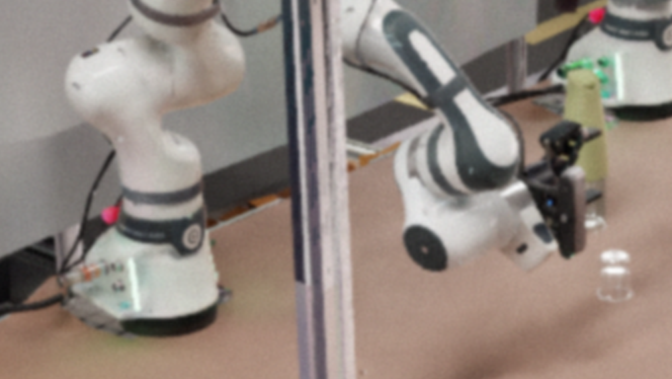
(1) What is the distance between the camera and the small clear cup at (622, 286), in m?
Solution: 4.2 metres.
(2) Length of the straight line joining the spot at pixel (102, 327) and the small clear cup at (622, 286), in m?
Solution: I'd say 0.7 metres.
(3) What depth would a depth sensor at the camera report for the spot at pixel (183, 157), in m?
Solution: The depth is 4.1 metres.
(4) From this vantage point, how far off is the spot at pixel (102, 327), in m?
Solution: That's 4.3 metres.
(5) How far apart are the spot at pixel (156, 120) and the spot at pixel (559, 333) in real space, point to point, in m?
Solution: About 0.6 metres.
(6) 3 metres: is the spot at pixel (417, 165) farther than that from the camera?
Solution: Yes.
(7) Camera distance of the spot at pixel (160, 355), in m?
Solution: About 4.2 metres.
